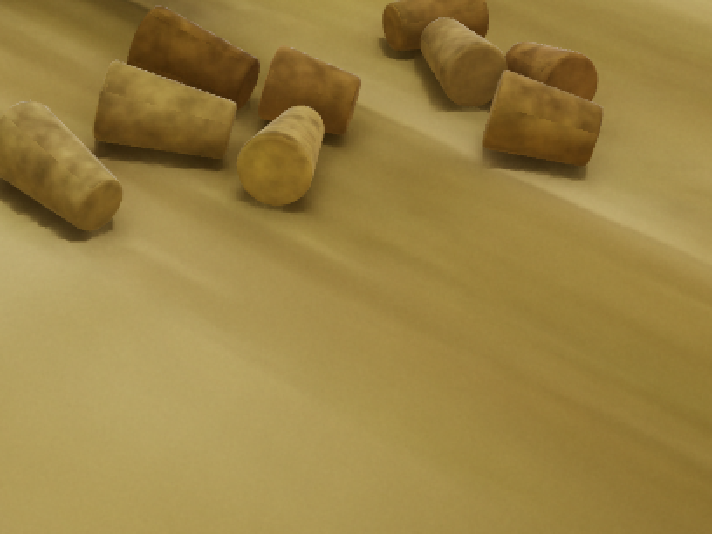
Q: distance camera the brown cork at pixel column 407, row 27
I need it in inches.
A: ~22.9 inches.
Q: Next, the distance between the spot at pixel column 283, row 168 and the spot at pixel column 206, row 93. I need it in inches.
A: ~1.4 inches.
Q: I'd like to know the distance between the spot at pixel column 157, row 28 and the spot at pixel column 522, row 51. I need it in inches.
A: ~4.5 inches.
